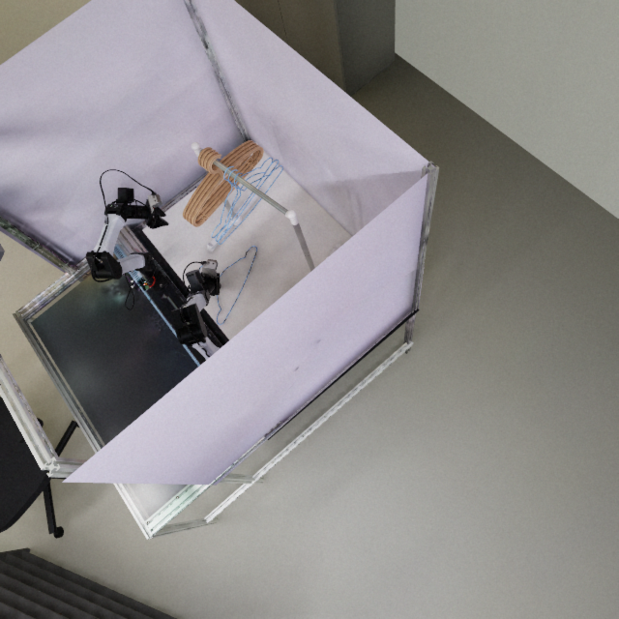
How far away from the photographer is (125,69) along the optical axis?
1.86 m

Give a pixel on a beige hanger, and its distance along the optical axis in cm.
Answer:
[201,221], 196.1 cm

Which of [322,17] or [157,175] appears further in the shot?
[322,17]

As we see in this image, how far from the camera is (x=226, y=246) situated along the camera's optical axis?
231.4cm

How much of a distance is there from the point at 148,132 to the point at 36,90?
48.9 centimetres

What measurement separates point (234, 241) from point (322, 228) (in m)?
0.41

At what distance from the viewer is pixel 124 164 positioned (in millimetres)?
2171

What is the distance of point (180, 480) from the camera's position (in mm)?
1675

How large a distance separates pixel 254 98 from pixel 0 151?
3.108 feet

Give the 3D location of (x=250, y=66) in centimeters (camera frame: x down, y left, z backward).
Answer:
(-86.8, 21.2, -179.8)

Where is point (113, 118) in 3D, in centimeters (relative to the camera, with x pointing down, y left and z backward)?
(-74.9, 76.8, -197.5)

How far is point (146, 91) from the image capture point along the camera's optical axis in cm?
198.2

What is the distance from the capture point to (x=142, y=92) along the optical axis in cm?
197.4

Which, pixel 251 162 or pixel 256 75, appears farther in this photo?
pixel 251 162

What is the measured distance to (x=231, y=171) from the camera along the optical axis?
5.813 ft

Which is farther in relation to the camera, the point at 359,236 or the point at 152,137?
the point at 152,137

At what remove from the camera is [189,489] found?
6.488ft

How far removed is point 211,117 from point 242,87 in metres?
0.30
